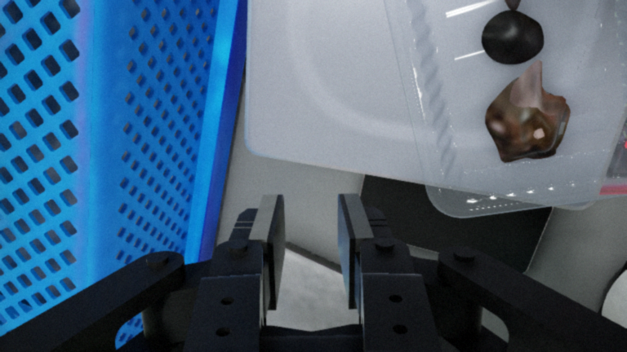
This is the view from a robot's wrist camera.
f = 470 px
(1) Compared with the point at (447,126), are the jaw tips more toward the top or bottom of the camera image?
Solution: bottom
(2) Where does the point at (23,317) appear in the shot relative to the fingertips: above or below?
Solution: below
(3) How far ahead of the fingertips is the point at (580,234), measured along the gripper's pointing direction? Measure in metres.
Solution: 0.213m
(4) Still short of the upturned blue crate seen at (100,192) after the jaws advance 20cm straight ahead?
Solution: no
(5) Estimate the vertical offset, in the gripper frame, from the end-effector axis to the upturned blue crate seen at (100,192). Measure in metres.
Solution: down by 0.042m
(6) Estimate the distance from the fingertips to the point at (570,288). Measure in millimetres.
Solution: 354mm
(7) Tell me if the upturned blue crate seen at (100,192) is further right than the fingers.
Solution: no
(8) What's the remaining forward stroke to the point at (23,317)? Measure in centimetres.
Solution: 16.4cm
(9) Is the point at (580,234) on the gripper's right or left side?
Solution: right
